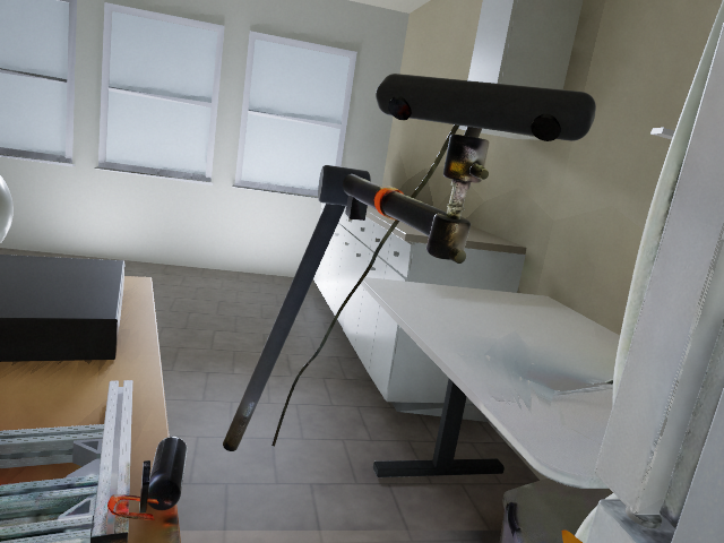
The z-distance from the camera to the spot at pixel (274, 508) is 6.0 feet.
The distance from the camera to the spot at pixel (203, 509) is 5.8 feet.
The estimated depth of the spot at pixel (179, 510) from the camera is 5.7 feet.
In the real scene, the spot at pixel (623, 520) and the spot at pixel (216, 527) are separated by 5.3 feet, point to point.
Of the spot at pixel (532, 534) and the spot at pixel (698, 414), the one farther from the camera is the spot at pixel (532, 534).
From where the picture was taken, the spot at pixel (216, 527) is about 5.5 feet away.
The straight-line distance between the spot at pixel (698, 414) and the spot at pixel (274, 508) is 5.7 feet.
The distance separating the spot at pixel (179, 510) and the spot at pixel (532, 534) is roughly 3.6 feet.
